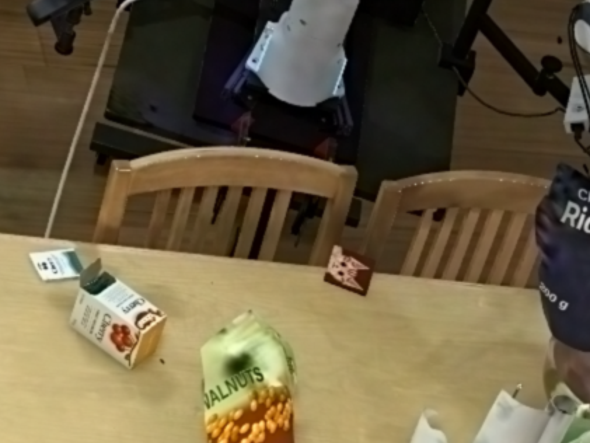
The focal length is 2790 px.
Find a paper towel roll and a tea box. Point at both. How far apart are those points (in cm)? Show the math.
Paper towel roll: at (523, 436), depth ≈ 431.9 cm
Tea box: at (119, 337), depth ≈ 448.4 cm
Offset in the image plane ≈ 64.5 cm
Depth offset = 448.4 - 431.9 = 16.5 cm
Straight-line distance = √(offset in the image plane² + depth offset²) = √(64.5² + 16.5²) = 66.6 cm
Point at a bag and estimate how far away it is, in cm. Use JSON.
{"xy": [261, 431], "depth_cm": 436.7}
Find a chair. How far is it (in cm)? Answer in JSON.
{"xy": [398, 192], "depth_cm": 487.2}
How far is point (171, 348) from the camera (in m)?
4.572
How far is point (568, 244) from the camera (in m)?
4.517
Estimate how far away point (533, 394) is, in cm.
473.4
